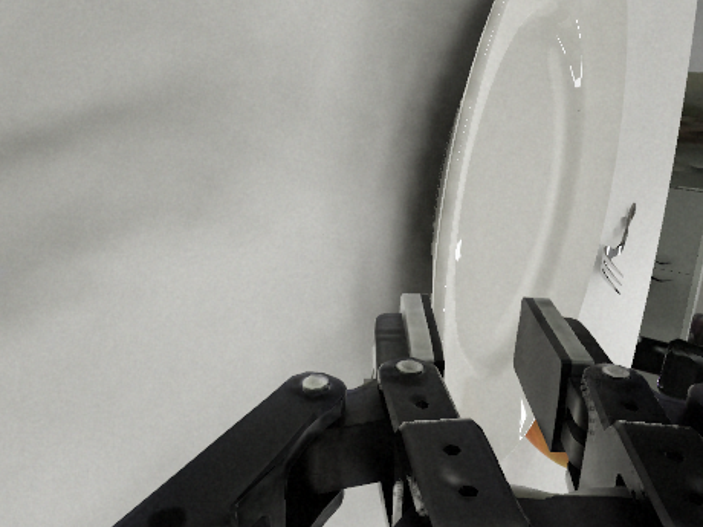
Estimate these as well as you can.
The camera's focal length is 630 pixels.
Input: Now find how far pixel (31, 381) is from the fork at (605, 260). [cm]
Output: 55.8 centimetres
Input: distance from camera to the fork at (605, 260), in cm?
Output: 58.8 centimetres
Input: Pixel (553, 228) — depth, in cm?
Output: 37.4 centimetres
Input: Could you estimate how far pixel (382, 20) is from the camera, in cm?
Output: 19.3 centimetres
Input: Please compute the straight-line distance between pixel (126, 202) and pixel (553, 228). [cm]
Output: 29.8 centimetres
